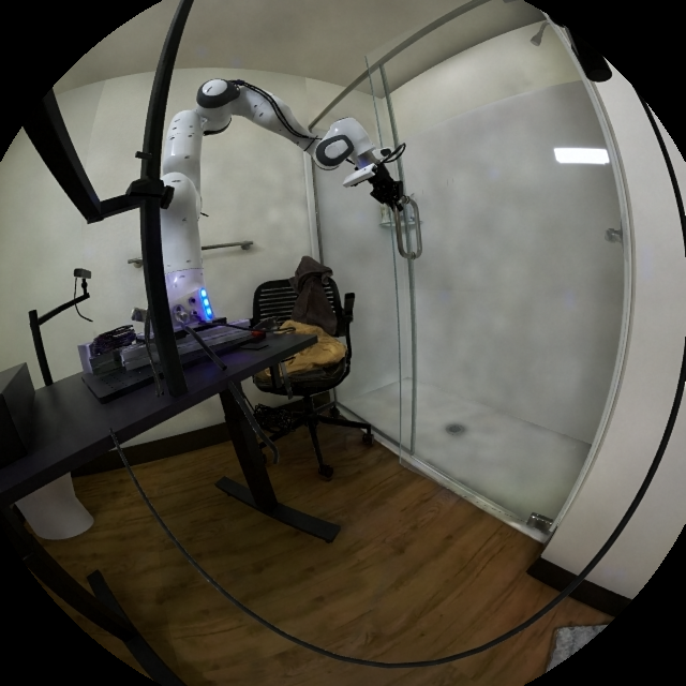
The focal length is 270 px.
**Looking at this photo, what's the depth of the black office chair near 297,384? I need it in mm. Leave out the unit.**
1023

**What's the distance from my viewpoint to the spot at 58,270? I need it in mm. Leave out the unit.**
782

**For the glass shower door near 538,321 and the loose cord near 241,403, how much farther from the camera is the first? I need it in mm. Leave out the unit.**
167

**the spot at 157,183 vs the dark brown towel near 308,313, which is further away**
dark brown towel near 308,313

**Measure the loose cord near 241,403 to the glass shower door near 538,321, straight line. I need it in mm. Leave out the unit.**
731

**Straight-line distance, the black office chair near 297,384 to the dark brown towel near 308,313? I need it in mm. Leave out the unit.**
482

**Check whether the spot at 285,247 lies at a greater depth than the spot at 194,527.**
yep

